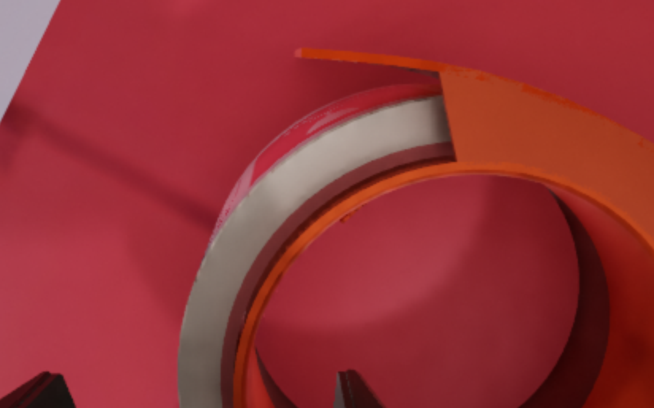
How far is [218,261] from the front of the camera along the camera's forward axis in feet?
0.411

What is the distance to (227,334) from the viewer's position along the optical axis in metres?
0.127

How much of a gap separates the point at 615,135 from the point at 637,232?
0.016 m

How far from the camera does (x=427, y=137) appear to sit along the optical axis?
4.86 inches

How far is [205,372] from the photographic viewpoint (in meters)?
0.129

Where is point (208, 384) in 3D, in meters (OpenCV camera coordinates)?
(-0.020, 0.031, 0.129)

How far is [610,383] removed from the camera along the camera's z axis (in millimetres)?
155

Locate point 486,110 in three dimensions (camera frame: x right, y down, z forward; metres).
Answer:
(0.024, -0.014, 0.117)

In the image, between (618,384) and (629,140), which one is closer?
(629,140)

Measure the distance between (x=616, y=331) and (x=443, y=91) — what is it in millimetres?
70

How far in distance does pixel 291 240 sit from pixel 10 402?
49 millimetres

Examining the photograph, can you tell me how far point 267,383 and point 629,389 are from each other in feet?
0.249

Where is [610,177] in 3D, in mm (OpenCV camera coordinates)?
(44, -4, 120)

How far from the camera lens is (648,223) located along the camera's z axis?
0.122 m

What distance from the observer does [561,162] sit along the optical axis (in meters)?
0.119

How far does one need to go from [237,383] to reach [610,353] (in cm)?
7.9

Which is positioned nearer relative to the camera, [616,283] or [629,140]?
[629,140]

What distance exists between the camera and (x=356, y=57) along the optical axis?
0.375 ft

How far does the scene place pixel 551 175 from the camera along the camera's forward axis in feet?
0.392
